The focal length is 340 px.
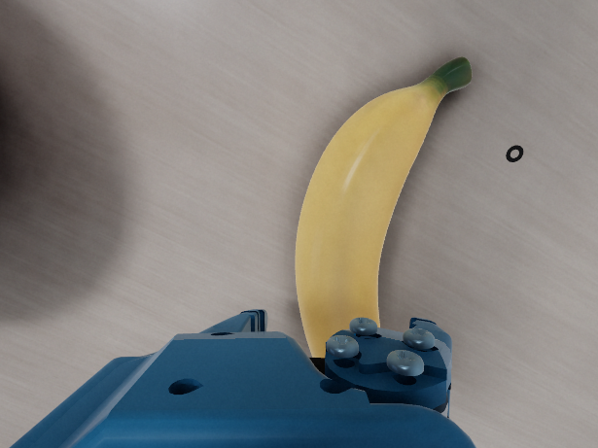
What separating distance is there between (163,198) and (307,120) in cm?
7.2

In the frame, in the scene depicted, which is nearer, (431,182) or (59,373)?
(431,182)

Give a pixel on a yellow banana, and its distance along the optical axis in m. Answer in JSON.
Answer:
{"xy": [335, 241], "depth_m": 0.118}

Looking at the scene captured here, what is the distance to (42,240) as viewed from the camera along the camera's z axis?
0.515ft

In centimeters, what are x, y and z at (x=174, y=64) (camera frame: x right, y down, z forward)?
(-4.8, -6.1, 13.0)

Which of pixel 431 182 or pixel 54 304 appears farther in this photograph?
pixel 54 304

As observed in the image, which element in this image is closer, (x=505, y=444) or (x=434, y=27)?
(x=434, y=27)

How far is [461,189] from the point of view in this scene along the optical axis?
0.149m

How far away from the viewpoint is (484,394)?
0.194 m

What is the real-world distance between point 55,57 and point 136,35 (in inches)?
1.30

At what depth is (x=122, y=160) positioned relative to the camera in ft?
0.470

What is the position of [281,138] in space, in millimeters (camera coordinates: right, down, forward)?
(-7, -35, 140)

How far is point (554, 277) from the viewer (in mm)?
166

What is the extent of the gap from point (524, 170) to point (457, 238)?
0.039 metres

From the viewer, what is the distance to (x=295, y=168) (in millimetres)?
145

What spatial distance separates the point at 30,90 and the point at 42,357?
139mm

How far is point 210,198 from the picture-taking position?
0.150m

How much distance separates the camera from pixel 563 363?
7.33 inches
